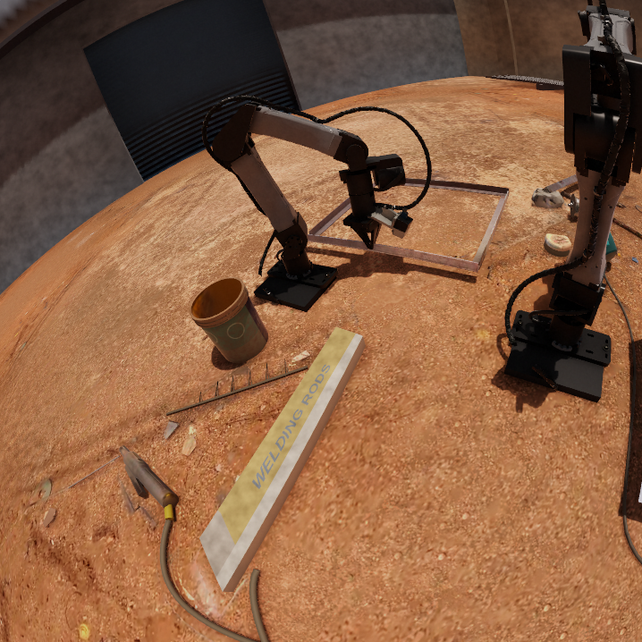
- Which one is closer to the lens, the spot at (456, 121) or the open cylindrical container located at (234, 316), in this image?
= open cylindrical container located at (234, 316)
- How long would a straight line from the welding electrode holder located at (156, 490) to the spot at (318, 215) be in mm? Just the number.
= 952
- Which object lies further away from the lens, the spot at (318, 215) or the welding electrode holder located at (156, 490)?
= spot at (318, 215)
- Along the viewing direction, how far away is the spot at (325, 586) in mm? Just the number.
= 327
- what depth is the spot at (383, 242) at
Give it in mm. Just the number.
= 846
